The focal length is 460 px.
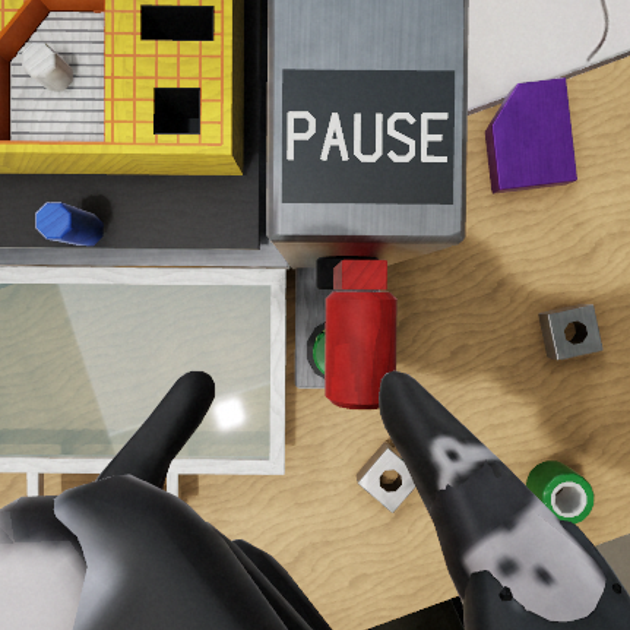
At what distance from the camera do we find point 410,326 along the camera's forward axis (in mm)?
280

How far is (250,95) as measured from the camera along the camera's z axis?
8.89 inches

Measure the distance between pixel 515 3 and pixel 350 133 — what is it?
0.24 m

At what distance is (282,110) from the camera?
4.54 inches

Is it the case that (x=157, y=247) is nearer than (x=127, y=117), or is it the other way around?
(x=127, y=117)

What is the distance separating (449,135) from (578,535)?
92 millimetres

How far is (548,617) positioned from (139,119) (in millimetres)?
207

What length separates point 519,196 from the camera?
0.907ft

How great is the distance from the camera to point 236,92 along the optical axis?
0.664 ft

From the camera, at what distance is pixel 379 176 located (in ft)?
0.38

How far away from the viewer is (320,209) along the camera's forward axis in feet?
0.38

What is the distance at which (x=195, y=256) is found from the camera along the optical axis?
0.806 ft

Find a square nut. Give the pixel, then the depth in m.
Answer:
(383,496), 0.273 m

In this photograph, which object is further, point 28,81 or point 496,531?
point 28,81

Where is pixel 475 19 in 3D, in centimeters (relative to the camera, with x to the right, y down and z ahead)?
(9.6, -17.7, 27.1)

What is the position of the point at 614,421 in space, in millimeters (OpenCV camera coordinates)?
(182, 64, 285)

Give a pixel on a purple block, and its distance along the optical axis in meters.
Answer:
(519, 154), 0.263 meters

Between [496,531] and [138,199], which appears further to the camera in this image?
[138,199]
